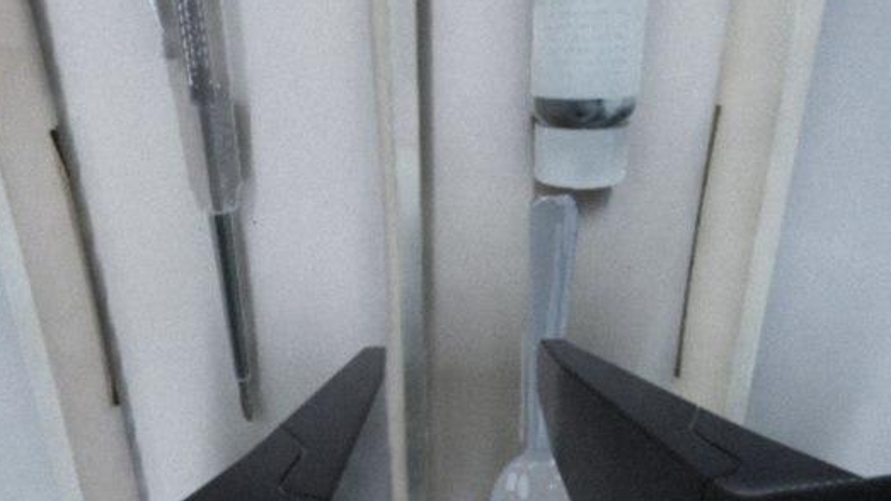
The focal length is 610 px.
Input: How far does the small bottle at x=595, y=14 sit to either side of the jaws? Report lengths in cm. Write numbers in words.
Output: Right: three centimetres.
Input: How far does the point at x=256, y=263 sit to either side of the jaws? Report lengths in cm. Write numbers in words.
Output: Left: five centimetres.
Input: Along the approach direction, how far must the gripper still advance to reach the small bottle at x=595, y=14? Report lengths in cm. Write numbers in words.
Output: Three centimetres.
Input: how far do the fingers have to go forward to get to the point at x=256, y=263
Report lengths in cm. Write numbers in words.
Output: Six centimetres.
